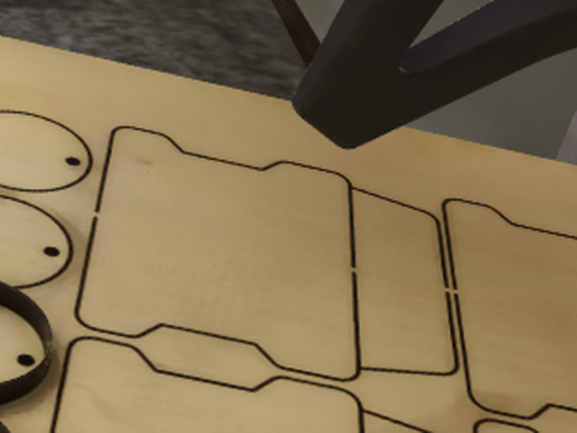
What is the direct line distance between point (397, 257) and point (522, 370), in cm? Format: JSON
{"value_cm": 5.4}
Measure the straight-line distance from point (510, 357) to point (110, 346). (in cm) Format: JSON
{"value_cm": 11.5}
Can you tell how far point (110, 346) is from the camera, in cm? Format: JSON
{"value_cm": 39.3}
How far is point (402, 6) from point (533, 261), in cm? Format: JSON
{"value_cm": 27.6}
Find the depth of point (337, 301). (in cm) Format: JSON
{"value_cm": 43.4}
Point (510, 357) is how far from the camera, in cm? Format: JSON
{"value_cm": 43.4}
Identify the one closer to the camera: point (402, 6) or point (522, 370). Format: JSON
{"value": "point (402, 6)"}
